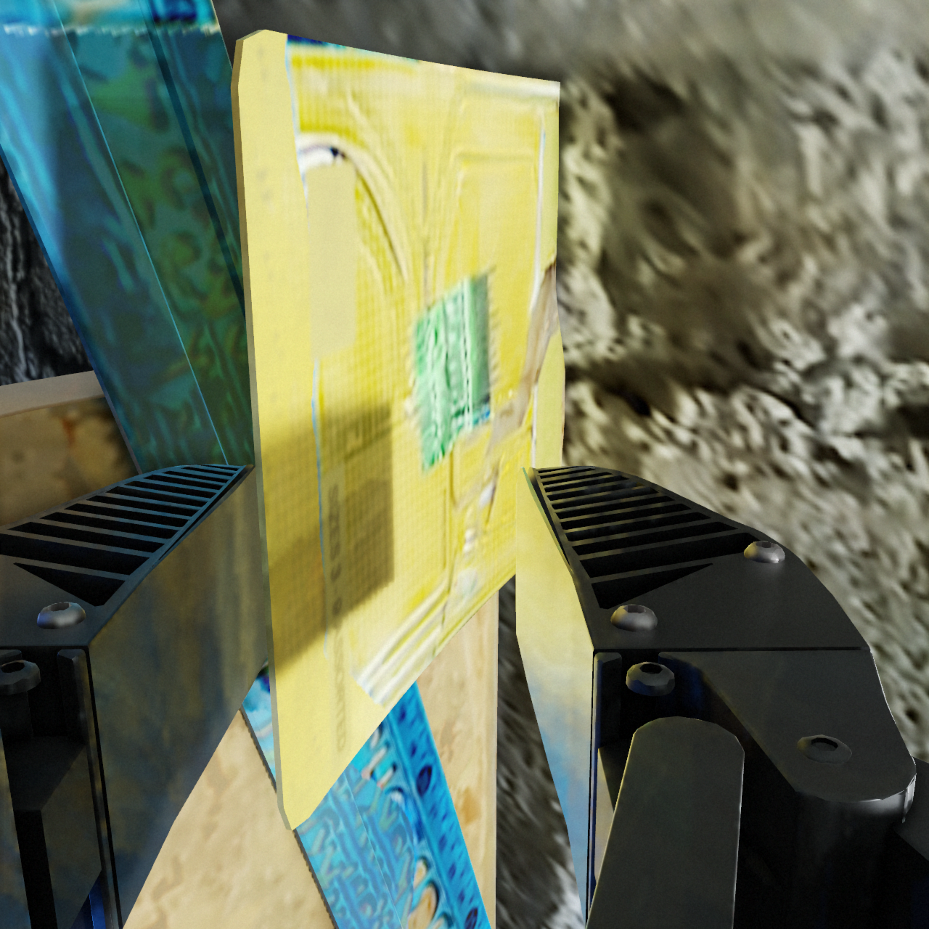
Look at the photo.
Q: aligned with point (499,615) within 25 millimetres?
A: No
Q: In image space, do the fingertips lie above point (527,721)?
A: Yes
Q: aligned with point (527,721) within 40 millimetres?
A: No
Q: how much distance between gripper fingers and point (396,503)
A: Roughly 15 millimetres
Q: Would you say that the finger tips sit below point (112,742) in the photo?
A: No
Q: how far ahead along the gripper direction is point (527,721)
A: Roughly 94 millimetres
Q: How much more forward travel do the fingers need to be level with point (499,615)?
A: Roughly 99 millimetres
